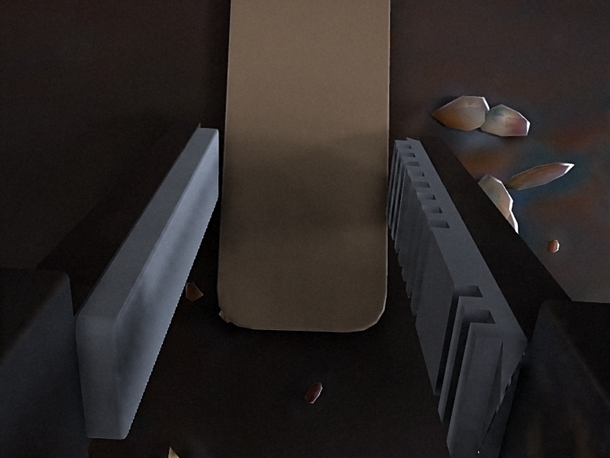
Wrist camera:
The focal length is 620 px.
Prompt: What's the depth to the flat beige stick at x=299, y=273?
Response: 9.6 cm.

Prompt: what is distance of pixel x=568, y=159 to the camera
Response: 11.2 cm.

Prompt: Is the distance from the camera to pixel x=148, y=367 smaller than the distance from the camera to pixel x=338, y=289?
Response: Yes.

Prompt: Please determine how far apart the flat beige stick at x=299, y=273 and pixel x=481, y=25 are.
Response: 6.1 cm.

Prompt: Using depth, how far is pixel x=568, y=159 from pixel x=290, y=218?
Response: 5.2 cm.

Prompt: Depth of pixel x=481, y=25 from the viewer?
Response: 11.8 cm.

